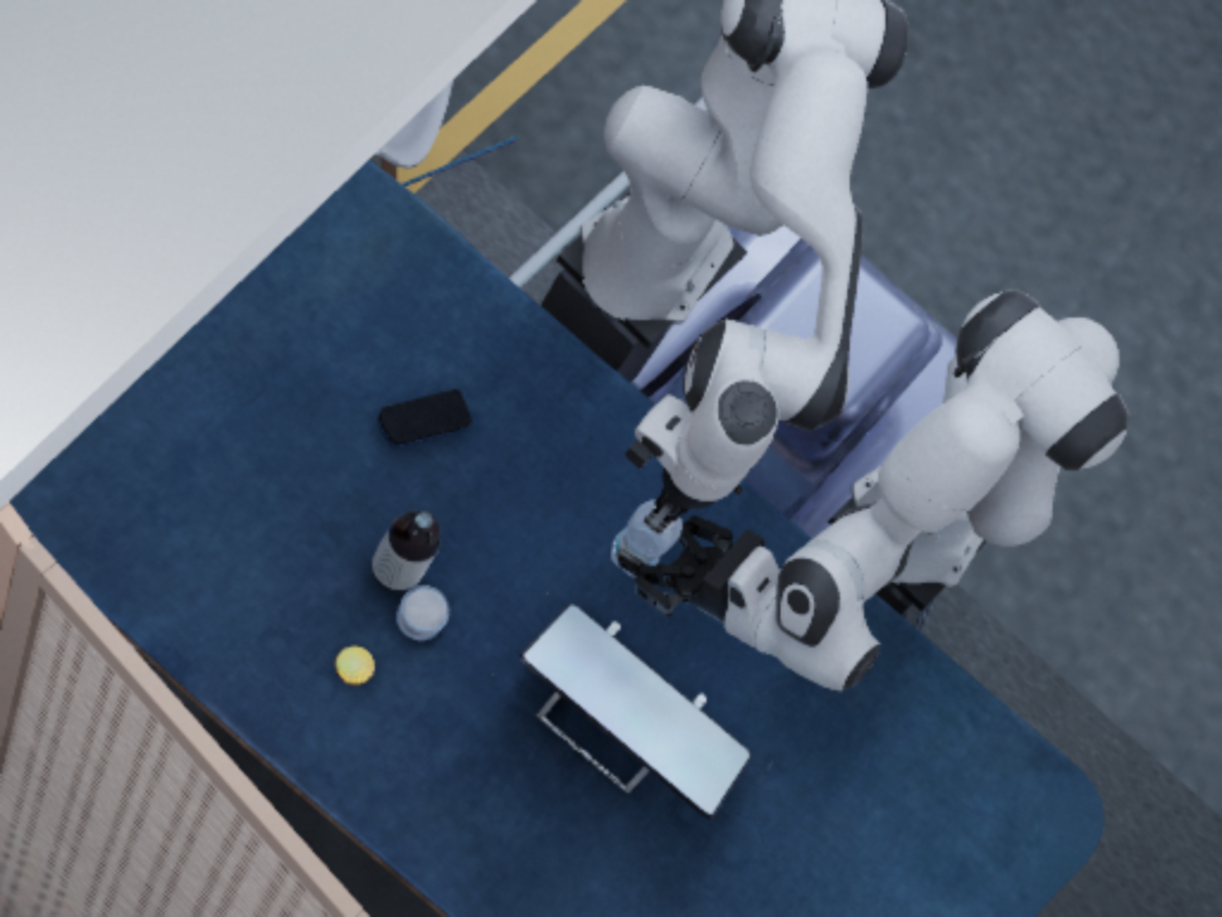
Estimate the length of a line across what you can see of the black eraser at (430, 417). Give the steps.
True size ≈ 11.8 cm
Edge pixels: (379, 431), (467, 408)
Size in the image = √((467 - 379)² + (431 - 408)²) = 91 px
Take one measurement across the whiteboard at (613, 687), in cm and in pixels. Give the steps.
True size ≈ 30.0 cm
Edge pixels: (544, 629), (732, 788)
Size in the image = √((732 - 544)² + (788 - 629)²) = 246 px
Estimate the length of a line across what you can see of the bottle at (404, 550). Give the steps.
True size ≈ 6.7 cm
Edge pixels: (382, 537), (429, 564)
Size in the image = √((429 - 382)² + (564 - 537)²) = 54 px
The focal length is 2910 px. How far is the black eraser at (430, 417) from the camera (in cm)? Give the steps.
Depth = focal length × true size / size in the image = 2910 × 11.8 / 91 = 377.3 cm
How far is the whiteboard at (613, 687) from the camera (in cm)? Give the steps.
Depth = focal length × true size / size in the image = 2910 × 30.0 / 246 = 354.9 cm
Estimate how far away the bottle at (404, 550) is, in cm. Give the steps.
Depth = focal length × true size / size in the image = 2910 × 6.7 / 54 = 361.1 cm
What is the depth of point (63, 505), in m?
3.570
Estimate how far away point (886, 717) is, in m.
3.749
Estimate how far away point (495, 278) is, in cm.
383.2
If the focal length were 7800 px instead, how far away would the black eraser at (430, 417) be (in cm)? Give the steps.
Depth = focal length × true size / size in the image = 7800 × 11.8 / 91 = 1011.4 cm
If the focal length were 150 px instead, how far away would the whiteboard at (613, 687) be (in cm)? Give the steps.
Depth = focal length × true size / size in the image = 150 × 30.0 / 246 = 18.3 cm
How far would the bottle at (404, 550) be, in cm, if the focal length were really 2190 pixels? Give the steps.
Depth = focal length × true size / size in the image = 2190 × 6.7 / 54 = 271.7 cm
